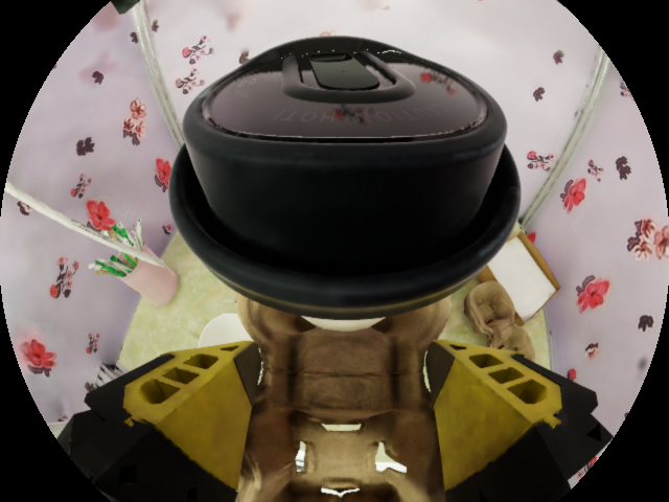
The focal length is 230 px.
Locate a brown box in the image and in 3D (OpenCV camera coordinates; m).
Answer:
(544,268), at (0.578, 0.048, 0.453)

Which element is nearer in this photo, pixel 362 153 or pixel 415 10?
pixel 362 153

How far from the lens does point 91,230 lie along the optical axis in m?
0.128

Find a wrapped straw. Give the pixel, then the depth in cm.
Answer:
(121, 247), 16.0 cm

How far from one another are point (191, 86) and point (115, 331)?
751 millimetres

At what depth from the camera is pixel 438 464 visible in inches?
2.40

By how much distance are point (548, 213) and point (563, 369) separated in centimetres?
46.8

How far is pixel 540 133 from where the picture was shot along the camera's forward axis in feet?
1.272

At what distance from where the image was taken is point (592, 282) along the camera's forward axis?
1.004 feet

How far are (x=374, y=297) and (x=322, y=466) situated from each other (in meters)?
0.133

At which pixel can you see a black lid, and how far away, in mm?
(272, 163), 23 mm

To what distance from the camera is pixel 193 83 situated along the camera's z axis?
45.4cm

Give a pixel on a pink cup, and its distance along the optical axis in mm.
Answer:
[146, 281], 401 mm

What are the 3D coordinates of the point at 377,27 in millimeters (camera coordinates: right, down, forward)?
(91, -469, 319)

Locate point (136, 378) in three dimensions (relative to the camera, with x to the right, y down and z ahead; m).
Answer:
(-0.056, 0.036, 0.041)

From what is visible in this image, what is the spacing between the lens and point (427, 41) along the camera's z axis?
0.320 m

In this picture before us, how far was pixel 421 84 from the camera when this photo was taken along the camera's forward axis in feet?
0.123

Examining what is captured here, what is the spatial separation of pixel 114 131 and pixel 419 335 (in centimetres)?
76.6

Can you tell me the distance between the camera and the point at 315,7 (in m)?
0.294

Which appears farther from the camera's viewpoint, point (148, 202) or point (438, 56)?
point (148, 202)

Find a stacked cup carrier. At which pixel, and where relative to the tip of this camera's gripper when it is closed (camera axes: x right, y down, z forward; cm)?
(496, 293), offset (34.8, 5.0, 32.3)

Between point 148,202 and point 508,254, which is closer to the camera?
point 508,254
